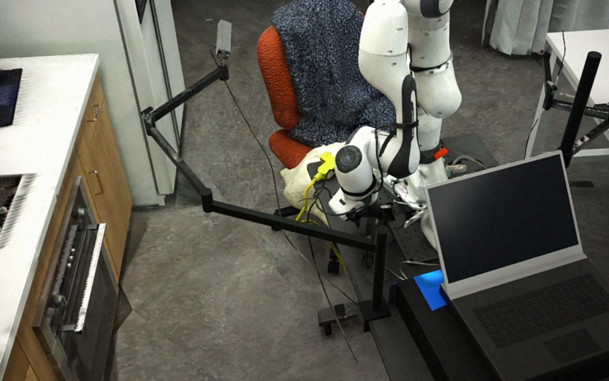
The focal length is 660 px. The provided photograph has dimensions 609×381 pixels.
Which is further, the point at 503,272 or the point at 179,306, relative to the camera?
the point at 179,306

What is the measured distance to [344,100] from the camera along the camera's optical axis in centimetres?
249.5

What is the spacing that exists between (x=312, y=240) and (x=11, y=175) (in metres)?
1.363

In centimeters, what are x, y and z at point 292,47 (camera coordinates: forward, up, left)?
(240.7, 52.3, 4.5)

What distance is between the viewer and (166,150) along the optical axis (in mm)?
1750

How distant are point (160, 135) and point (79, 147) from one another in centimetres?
53.4

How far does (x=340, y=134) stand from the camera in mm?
2593

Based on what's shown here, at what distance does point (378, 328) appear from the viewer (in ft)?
5.373

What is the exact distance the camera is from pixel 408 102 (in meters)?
1.523

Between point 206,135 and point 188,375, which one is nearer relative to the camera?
point 188,375

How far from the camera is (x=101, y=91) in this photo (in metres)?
2.521

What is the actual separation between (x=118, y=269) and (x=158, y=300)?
211 mm

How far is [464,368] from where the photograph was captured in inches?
56.91

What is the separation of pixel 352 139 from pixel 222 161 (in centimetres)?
177.5

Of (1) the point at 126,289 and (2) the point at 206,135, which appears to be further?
(2) the point at 206,135

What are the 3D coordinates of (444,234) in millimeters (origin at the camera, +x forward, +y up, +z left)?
(1551, -105, -332)

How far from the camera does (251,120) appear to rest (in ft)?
11.783
